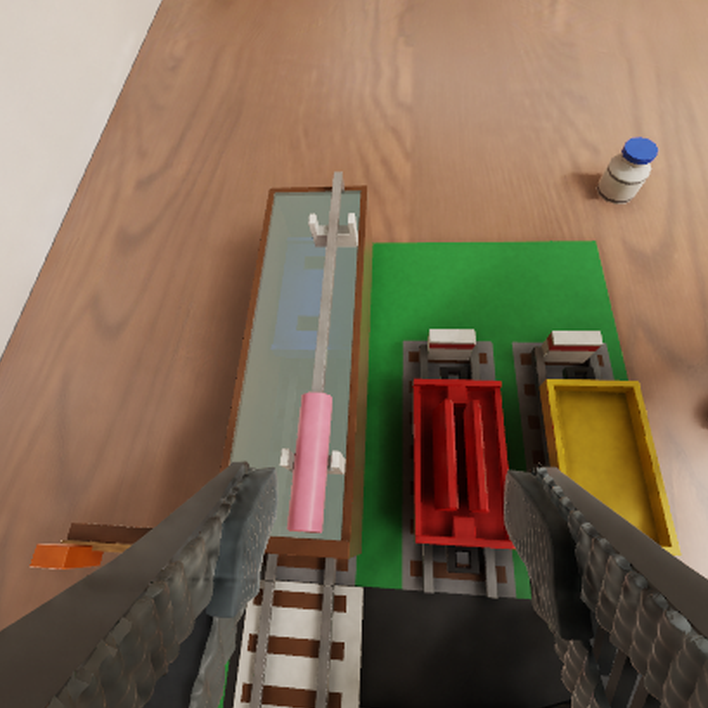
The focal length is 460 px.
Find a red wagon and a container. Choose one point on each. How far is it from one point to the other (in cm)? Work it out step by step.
Red wagon: pixel (444, 449), depth ≈ 26.8 cm
Container: pixel (617, 173), depth ≈ 38.9 cm
Gap in the image plane ≈ 26.1 cm
Depth gap = 38.9 − 26.8 = 12.1 cm
Distance = √(gap in the image plane² + depth gap²) = √(26.1² + 12.1²) = 28.8 cm
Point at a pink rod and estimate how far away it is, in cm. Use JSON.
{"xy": [314, 402], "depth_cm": 24.0}
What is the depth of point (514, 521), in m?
0.09
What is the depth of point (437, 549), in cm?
29.7
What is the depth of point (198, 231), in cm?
44.8
